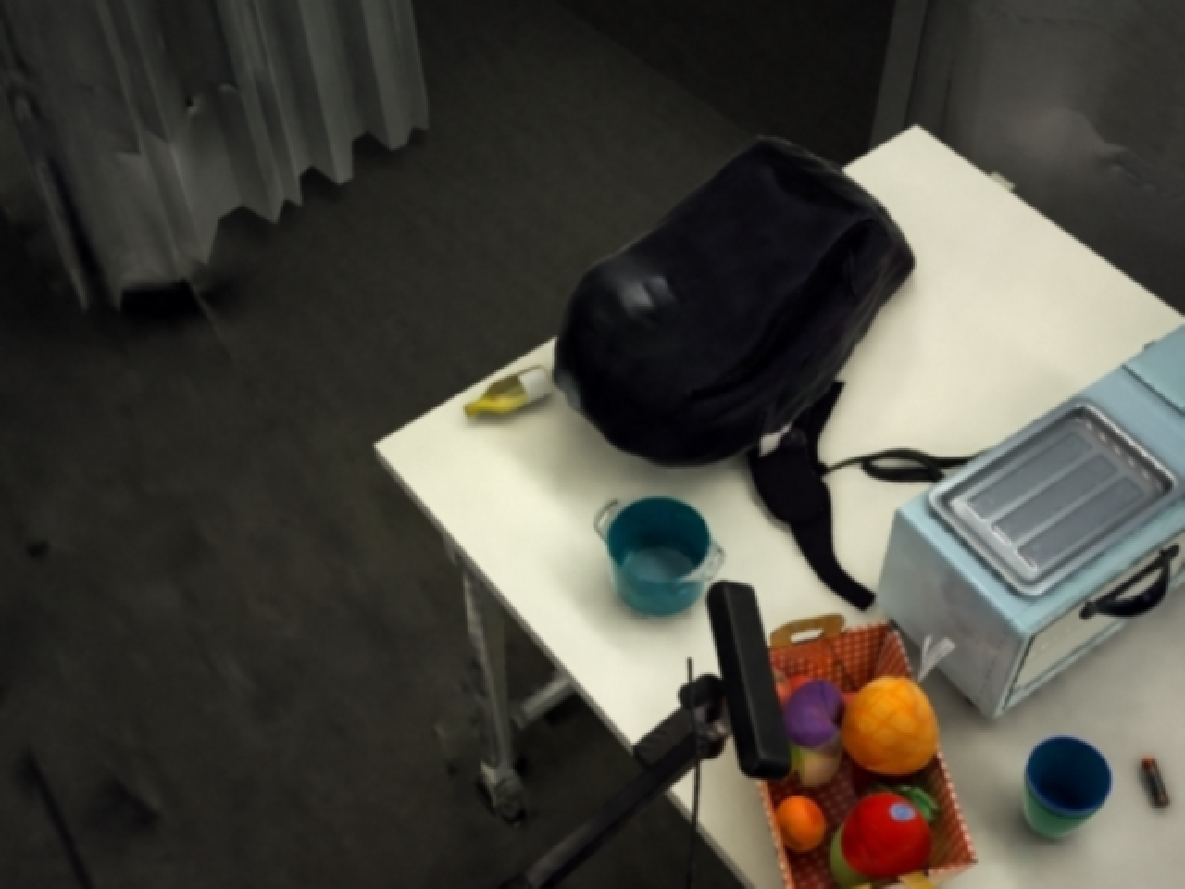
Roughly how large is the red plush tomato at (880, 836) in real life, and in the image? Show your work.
Physical size ≈ 8.4 cm
Edges: (840, 836), (932, 836)
Apparent size = 932 - 840 = 92 px
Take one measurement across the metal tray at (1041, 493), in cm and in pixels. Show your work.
Physical size ≈ 15.2 cm
Edges: (1016, 434), (1099, 553)
Apparent size = √((1099 - 1016)² + (553 - 434)²) = 145 px
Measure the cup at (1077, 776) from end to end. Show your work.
Physical size ≈ 8.0 cm
Edges: (1028, 776), (1110, 776)
Apparent size = 1110 - 1028 = 82 px
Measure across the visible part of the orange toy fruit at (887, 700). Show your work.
Physical size ≈ 7.4 cm
Edges: (855, 695), (933, 708)
Apparent size = √((933 - 855)² + (708 - 695)²) = 79 px
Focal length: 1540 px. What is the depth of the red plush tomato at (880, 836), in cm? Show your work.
Depth = focal length × physical size / apparent size = 1540 × 8.4 / 92 = 140.6 cm
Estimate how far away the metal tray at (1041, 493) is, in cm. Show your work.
Depth = focal length × physical size / apparent size = 1540 × 15.2 / 145 = 161.4 cm
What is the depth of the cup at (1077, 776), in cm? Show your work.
Depth = focal length × physical size / apparent size = 1540 × 8.0 / 82 = 150.2 cm
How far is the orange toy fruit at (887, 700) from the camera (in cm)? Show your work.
Depth = focal length × physical size / apparent size = 1540 × 7.4 / 79 = 144.3 cm
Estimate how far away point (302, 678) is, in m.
2.54
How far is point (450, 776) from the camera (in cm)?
242.4
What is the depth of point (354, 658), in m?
2.56
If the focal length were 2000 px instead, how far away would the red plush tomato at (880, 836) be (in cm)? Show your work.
Depth = focal length × physical size / apparent size = 2000 × 8.4 / 92 = 182.6 cm
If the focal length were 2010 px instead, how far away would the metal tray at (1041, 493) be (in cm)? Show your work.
Depth = focal length × physical size / apparent size = 2010 × 15.2 / 145 = 210.7 cm
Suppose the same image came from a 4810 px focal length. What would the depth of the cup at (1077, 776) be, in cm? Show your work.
Depth = focal length × physical size / apparent size = 4810 × 8.0 / 82 = 469.3 cm
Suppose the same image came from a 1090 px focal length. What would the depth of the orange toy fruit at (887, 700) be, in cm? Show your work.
Depth = focal length × physical size / apparent size = 1090 × 7.4 / 79 = 102.1 cm
